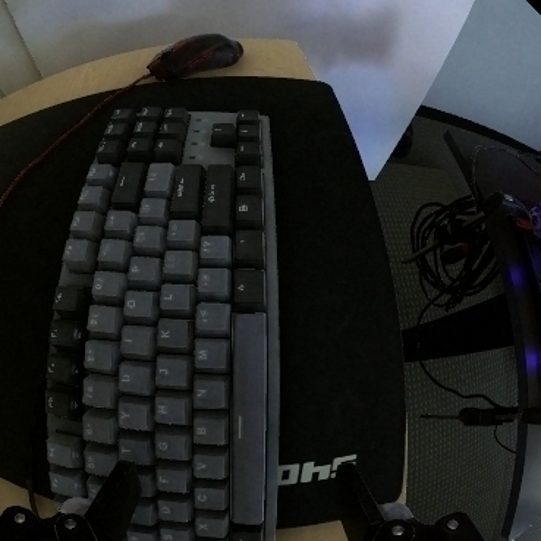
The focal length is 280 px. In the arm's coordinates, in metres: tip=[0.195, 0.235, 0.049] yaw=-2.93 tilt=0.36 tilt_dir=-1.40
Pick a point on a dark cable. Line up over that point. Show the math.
Dark cable: at (38, 396)
Going straight down, the gripper lands at: (236, 461)
Gap right in the image ≈ -0.137 m
Gap up in the image ≈ 0.015 m
Image right, in the arm's axes = (cos(yaw), sin(yaw)) = (cos(-2.93), sin(-2.93)) = (-0.978, -0.210)
Image up, in the arm's axes = (-sin(yaw), cos(yaw)) = (0.210, -0.978)
Move = gap right × image right + gap up × image up = -0.137 × (-0.978, -0.210) + 0.015 × (0.210, -0.978) = (0.137, 0.014) m
Target = tip + move = (0.195, 0.235) + (0.137, 0.014) = (0.332, 0.249) m
Distance to move = √(0.137² + 0.014²) = 0.138 m
Lined up before the move (within 0.02 m)? 0.138 ≥ 0.02, so no
